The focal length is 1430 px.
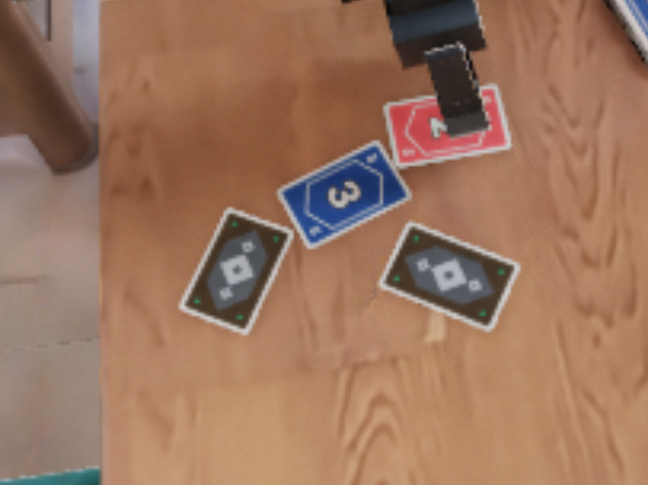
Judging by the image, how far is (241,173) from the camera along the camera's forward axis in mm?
1045

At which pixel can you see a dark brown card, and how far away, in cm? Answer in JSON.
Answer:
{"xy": [237, 301], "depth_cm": 100.3}

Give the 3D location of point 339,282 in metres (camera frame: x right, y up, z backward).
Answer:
(0.010, -0.027, -1.004)

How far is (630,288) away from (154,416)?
33.2 cm

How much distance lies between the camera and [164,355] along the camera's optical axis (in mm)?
995

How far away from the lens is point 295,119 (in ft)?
3.473

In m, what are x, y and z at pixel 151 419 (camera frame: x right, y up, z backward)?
(-0.117, -0.120, -0.977)

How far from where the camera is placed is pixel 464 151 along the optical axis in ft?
3.388

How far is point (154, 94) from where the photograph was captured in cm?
107.9

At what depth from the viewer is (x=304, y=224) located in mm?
1021

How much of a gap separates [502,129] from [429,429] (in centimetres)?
22.6

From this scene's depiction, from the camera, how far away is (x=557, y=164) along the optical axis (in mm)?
1025

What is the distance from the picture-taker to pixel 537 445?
948 mm

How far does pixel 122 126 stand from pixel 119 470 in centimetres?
26.2
